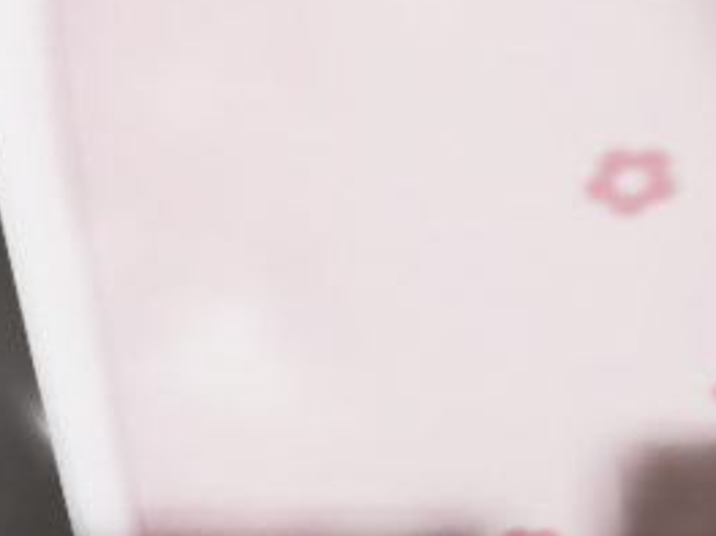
How far does the camera sit from the surface at x=137, y=325? I need it in meters. No need to be exact. Tell me briefly.
0.11 m, roughly.
Please verify whether the lens is less than 0.2 m from the surface at x=31, y=229. Write 1 for yes and 0 for no.
1
Is the surface at x=341, y=61 nearer the camera than the surface at x=230, y=496 is? Write 1 for yes and 0 for no.
1
The surface at x=349, y=412 — depth? I need it in meters. No need to be exact. Tell me briefly.
That's 0.11 m.
need distance the surface at x=349, y=412 to the surface at x=137, y=325
I need it in meters. No need to be exact. Tell me briefly.
I get 0.02 m.
The surface at x=300, y=80 is how far from the camera? I need it in meters. No need to be exact. Tell me briefly.
About 0.09 m from the camera.
Range to the surface at x=358, y=197? I need it in meters. No need to be exact. Tell me briefly.
It's 0.10 m away.
